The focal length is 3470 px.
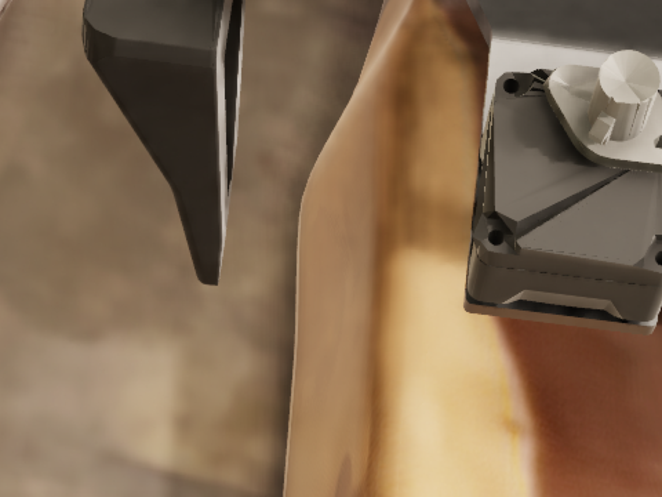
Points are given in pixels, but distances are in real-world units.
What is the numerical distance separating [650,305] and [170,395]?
0.172m

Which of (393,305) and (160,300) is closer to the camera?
(393,305)

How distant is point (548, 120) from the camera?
1.431 feet

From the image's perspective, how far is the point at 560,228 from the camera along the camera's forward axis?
16.95 inches

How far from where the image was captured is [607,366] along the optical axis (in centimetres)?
56.2

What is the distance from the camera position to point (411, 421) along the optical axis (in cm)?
54.5

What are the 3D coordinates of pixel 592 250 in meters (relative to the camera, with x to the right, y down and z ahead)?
(0.032, 0.000, 0.430)

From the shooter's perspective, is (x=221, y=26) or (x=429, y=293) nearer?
(x=221, y=26)

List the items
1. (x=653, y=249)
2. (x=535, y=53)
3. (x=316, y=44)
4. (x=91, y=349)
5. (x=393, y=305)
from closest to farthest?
(x=653, y=249), (x=535, y=53), (x=393, y=305), (x=91, y=349), (x=316, y=44)

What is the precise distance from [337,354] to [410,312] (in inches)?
0.95

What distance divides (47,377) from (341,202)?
5.9 cm

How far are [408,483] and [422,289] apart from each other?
0.114ft

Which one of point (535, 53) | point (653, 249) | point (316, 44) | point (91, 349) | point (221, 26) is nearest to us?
point (653, 249)

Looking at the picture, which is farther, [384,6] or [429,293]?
[384,6]

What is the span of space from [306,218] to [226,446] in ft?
0.144

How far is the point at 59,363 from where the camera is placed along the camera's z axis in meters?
0.596

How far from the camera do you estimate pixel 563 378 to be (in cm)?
55.8

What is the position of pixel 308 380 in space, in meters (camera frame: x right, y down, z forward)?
(-0.004, 0.022, 0.590)

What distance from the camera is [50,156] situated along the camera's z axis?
0.614 meters

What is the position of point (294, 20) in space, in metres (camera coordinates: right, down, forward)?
(-0.007, -0.042, 0.640)

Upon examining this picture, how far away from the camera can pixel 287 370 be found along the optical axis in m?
0.606

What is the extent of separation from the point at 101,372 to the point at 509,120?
0.177 metres

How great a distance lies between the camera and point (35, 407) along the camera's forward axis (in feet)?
1.938
